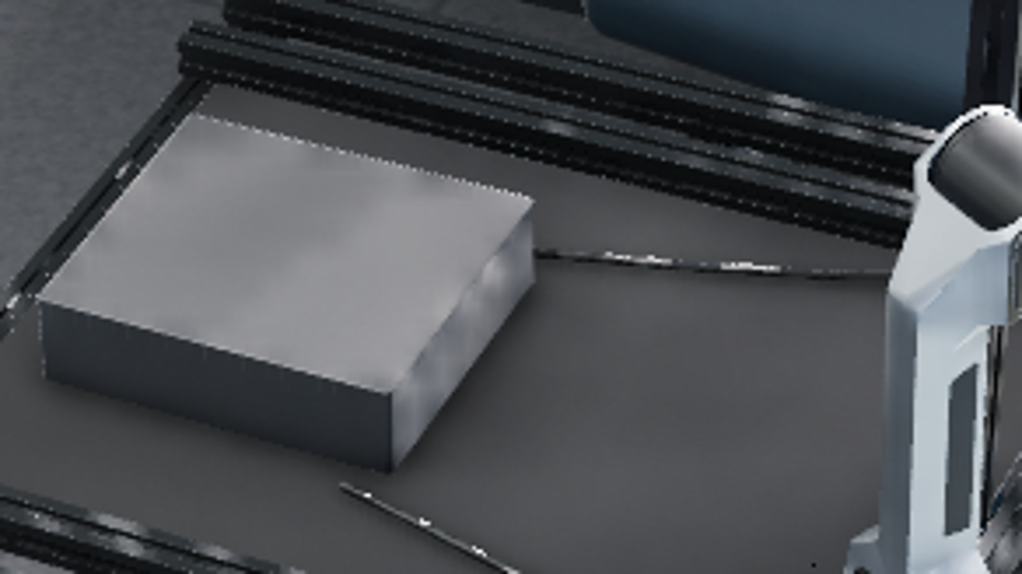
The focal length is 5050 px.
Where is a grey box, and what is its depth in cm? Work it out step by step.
Pixel: (323, 302)
Opposite edges: (91, 234), (486, 344)
Span in pixels = sqrt((486 - 91)**2 + (344 - 234)**2) = 410 px
Actual span ~ 27.6 cm
Depth = focal length * actual span / span in pixels = 5050 * 27.6 / 410 = 340.0 cm
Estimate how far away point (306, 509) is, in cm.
329.5
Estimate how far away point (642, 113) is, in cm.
357.6
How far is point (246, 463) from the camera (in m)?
3.33
